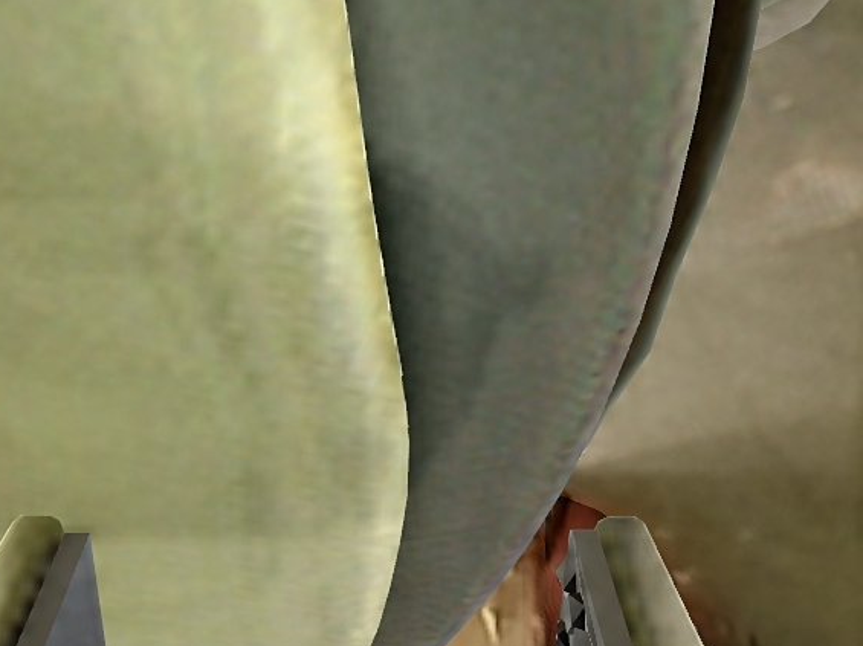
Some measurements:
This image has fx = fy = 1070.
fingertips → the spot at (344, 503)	3 cm
